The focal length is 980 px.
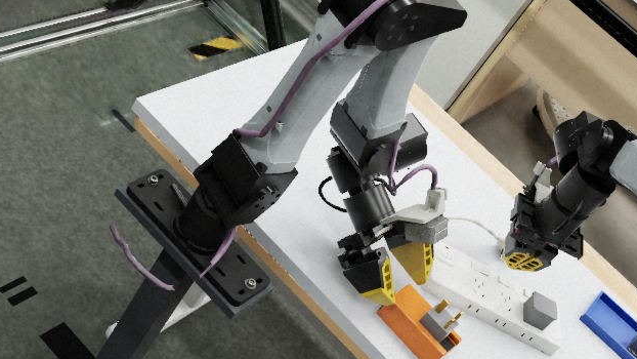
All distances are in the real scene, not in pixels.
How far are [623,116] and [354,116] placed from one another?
1.592m

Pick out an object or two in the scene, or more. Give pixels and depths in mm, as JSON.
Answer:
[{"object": "tray", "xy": [622, 324], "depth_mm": 1516}, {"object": "orange box", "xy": [404, 316], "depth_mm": 1235}]

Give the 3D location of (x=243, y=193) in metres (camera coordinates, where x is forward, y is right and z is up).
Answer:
(1.088, -0.084, -0.015)

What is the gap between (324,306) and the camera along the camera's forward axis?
4.092ft

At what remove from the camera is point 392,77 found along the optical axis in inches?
42.39

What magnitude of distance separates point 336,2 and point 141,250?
3.696 ft

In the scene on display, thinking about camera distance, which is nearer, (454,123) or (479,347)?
(479,347)

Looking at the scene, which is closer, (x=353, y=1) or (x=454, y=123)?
(x=353, y=1)

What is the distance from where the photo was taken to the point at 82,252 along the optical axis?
75.43 inches

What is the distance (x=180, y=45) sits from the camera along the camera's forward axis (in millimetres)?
2556

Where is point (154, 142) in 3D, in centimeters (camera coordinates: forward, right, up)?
(132.4, -22.3, 5.1)

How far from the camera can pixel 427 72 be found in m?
2.808

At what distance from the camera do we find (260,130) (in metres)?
1.068

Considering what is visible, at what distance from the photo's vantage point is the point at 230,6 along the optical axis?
2729 mm

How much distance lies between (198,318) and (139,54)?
31.43 inches

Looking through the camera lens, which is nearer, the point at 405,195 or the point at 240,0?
the point at 405,195

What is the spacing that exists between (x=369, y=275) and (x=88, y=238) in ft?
2.983

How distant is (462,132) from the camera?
5.669 feet
